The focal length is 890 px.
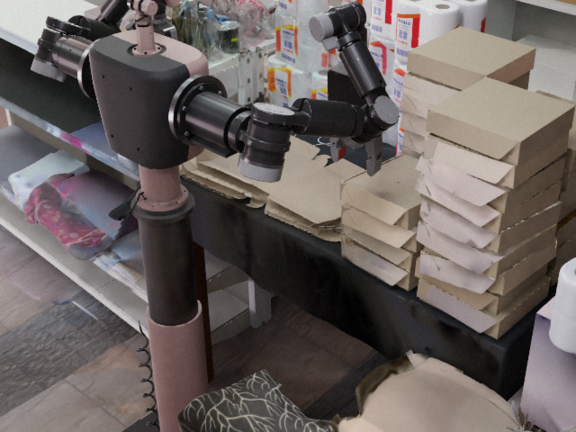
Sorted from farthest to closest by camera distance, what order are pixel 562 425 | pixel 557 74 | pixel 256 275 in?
pixel 557 74 > pixel 256 275 > pixel 562 425

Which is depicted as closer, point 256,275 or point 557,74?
point 256,275

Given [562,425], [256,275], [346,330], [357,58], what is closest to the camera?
[357,58]

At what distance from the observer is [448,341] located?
224.8 centimetres

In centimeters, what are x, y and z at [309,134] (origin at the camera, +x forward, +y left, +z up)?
(193.6, -4.6, 17.7)

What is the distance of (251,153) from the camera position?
6.188ft

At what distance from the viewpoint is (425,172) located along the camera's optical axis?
2106 millimetres

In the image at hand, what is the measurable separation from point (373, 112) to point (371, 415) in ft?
2.375

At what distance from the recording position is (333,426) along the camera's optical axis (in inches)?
83.39

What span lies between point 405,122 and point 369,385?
72.5cm

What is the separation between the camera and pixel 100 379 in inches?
137.05

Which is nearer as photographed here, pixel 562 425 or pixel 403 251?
pixel 562 425

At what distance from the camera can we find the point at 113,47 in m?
2.106

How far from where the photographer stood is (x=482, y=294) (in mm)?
2142

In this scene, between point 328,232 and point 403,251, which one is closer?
point 403,251

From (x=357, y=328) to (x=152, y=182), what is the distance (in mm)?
714

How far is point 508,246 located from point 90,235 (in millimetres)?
1977

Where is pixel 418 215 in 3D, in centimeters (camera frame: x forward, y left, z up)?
(222.5, -32.6, 0.1)

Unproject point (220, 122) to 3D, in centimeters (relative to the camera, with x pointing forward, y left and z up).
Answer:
(192.9, 14.5, 20.1)

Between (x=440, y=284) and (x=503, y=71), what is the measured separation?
562 mm

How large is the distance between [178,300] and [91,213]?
51.74 inches

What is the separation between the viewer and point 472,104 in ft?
6.701

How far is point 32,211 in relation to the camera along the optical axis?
3.632 metres
